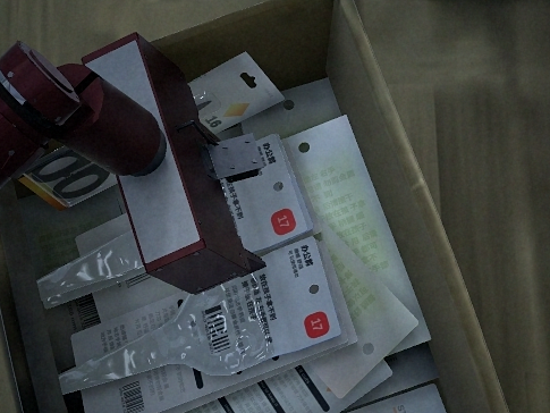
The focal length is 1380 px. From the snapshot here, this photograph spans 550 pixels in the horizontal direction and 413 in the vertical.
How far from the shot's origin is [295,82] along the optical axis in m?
1.144

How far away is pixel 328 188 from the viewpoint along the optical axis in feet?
3.541

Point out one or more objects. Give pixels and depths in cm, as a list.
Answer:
- white card (217, 115): 109.5 cm

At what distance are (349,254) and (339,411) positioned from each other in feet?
0.388

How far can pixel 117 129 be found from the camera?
82.2cm

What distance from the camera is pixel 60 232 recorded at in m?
1.144

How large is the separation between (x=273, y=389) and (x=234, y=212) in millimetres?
139

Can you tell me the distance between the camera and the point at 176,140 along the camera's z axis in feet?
2.976

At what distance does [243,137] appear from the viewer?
968 mm

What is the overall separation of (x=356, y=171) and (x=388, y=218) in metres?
0.049

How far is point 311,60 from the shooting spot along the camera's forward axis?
1.097 m

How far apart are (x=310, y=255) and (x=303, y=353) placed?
74mm

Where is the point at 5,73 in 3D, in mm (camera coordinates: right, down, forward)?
(-148, -73, 754)

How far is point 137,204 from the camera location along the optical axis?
0.893m

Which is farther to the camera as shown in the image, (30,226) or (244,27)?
(30,226)

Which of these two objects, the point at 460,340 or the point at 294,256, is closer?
the point at 460,340

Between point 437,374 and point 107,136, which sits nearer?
point 107,136

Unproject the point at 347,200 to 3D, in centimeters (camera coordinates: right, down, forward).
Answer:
(5.7, -0.5, 107.4)
